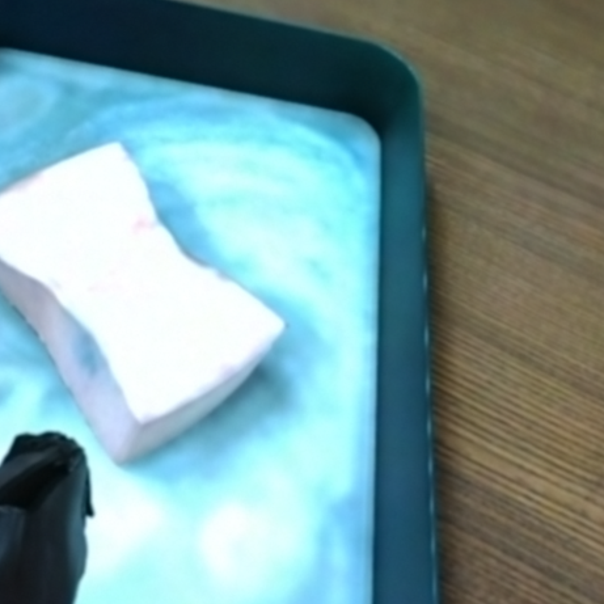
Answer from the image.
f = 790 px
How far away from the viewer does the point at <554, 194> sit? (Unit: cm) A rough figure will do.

34 centimeters

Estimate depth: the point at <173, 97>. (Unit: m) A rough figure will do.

0.32 meters

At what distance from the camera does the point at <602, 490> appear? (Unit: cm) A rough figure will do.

27 centimeters

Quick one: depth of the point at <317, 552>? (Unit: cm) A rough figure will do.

24 centimeters

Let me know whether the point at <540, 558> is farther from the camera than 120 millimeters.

yes

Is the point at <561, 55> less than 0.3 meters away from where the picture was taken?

no

